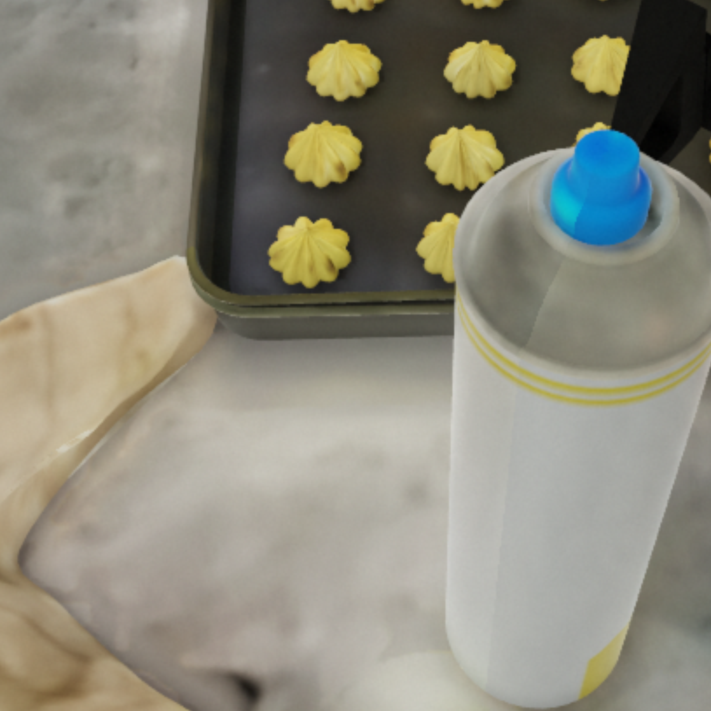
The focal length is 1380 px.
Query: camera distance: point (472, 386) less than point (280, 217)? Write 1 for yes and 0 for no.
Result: 1
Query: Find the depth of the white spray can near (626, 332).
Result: around 303mm
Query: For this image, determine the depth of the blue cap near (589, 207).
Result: around 297mm
